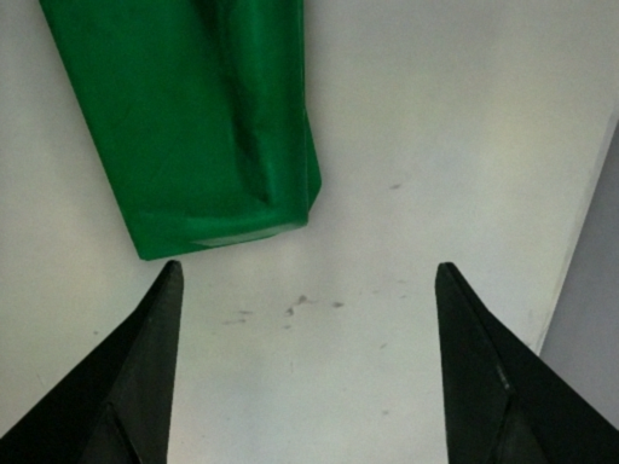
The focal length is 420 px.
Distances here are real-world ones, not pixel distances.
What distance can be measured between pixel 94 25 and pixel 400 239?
223mm

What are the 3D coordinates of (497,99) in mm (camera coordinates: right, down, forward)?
(118, -83, 265)

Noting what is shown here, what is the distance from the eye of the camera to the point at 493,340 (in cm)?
11.0

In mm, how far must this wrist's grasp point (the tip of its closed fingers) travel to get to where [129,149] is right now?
130

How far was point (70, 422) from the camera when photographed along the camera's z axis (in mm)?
91

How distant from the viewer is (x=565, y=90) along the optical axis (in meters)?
0.27

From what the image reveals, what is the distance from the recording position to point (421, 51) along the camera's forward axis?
237mm

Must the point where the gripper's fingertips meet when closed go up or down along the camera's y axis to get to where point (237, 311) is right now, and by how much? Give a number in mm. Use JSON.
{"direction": "down", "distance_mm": 36}

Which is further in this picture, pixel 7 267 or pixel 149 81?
pixel 7 267

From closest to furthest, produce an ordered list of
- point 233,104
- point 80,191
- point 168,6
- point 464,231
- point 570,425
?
point 570,425 → point 168,6 → point 233,104 → point 80,191 → point 464,231

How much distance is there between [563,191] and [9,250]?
37.6cm

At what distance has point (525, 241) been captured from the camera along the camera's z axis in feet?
1.11

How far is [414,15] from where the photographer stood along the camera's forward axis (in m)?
0.23

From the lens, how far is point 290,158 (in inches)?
9.35

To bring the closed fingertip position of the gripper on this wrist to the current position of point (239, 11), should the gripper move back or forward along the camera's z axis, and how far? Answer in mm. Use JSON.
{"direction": "forward", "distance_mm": 41}

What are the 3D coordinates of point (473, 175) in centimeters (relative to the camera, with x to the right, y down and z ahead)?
(11.3, -3.9, 29.2)

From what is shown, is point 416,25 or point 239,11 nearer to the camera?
point 239,11

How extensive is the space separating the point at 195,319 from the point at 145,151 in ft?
0.43

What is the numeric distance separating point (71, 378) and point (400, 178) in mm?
224

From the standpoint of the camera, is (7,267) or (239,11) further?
(7,267)

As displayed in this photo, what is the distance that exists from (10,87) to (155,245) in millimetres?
104

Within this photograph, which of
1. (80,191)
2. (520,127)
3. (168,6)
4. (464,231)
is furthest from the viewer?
(464,231)

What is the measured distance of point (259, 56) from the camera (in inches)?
7.97

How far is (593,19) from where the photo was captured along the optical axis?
0.829 feet

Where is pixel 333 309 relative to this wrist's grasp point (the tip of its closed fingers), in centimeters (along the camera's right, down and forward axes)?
(1.8, 3.9, 17.7)

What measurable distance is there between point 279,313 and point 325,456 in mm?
210

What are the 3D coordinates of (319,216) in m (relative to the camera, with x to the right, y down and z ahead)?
(0.007, -0.010, 0.279)
